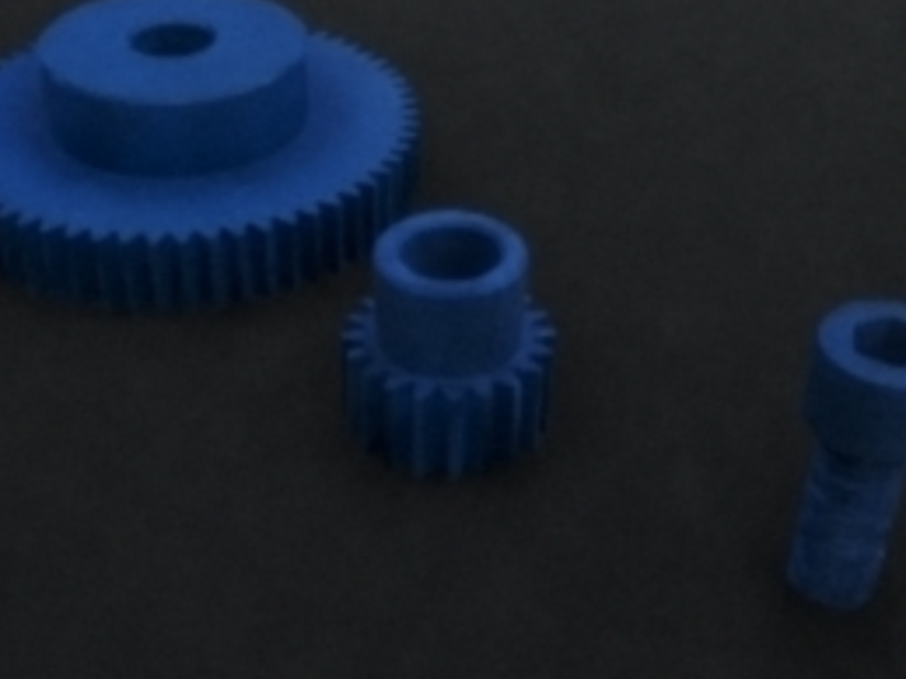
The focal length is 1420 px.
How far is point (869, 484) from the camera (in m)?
0.123
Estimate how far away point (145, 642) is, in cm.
12.6
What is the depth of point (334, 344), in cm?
16.3
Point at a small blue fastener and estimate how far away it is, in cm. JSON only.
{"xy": [897, 348], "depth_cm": 12.2}
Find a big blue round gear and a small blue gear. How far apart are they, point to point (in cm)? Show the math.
Big blue round gear: pixel (61, 201), depth ≈ 16.8 cm
Small blue gear: pixel (442, 292), depth ≈ 13.6 cm
Difference across the image ≈ 4.7 cm
Depth difference = 16.8 - 13.6 = 3.2 cm
Distance = sqrt(difference across the image^2 + depth difference^2) = sqrt(4.7^2 + 3.2^2) = 5.7 cm
